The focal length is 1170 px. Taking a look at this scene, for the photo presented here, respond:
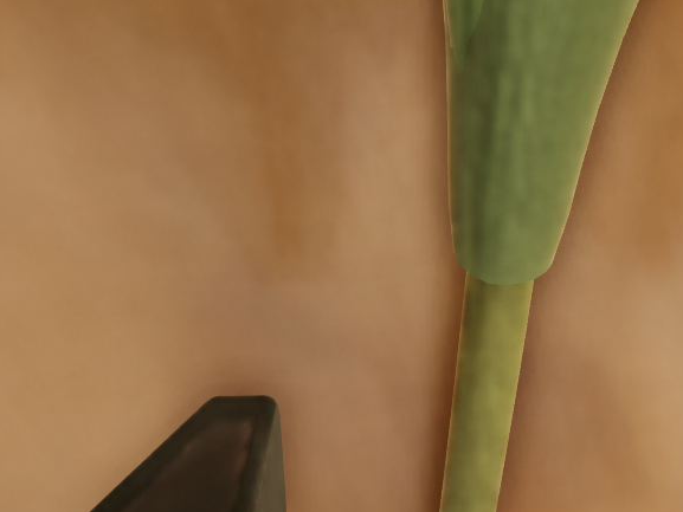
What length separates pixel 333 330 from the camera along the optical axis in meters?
0.085

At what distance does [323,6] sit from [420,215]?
0.016 metres

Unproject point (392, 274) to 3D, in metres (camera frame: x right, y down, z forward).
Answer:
(0.004, 0.001, 0.082)

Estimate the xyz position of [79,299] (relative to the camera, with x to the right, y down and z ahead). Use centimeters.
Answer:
(-1.9, 0.3, 8.4)

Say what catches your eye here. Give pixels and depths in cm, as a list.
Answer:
- tulip flower [545,45]: 5.3 cm

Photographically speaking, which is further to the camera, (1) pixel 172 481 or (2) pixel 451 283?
(2) pixel 451 283

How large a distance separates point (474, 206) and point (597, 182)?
1.9cm

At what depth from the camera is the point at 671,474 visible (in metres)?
0.092

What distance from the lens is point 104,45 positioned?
0.239ft

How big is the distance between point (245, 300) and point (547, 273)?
0.021 meters

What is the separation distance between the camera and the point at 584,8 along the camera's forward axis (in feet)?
0.171

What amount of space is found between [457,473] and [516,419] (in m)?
0.013

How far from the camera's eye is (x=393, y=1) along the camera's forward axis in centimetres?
7.0

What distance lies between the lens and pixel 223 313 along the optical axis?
0.084m

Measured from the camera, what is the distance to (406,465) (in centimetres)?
9.2

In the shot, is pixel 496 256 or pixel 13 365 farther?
pixel 13 365

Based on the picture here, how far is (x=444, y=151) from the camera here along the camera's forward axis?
0.076 m
